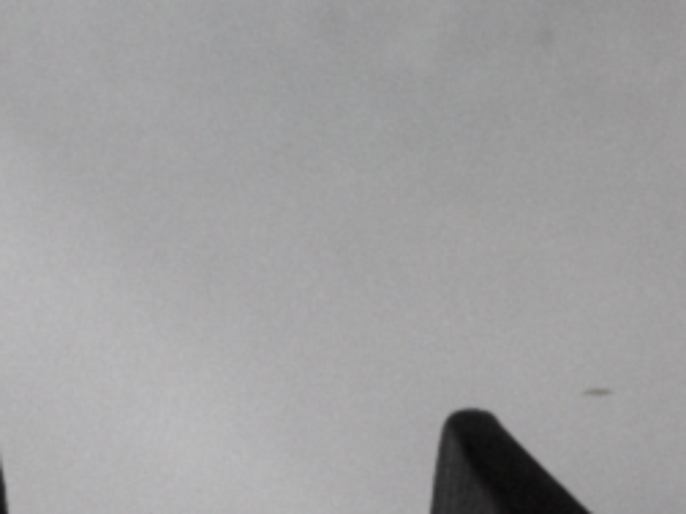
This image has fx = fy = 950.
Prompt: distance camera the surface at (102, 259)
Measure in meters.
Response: 0.188 meters.

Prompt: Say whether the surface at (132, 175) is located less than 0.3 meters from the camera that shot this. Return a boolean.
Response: True

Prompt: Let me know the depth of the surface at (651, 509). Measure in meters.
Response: 0.255 meters.

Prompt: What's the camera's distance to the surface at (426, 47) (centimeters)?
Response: 18.7 centimeters.

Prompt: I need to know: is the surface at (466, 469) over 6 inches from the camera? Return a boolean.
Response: False

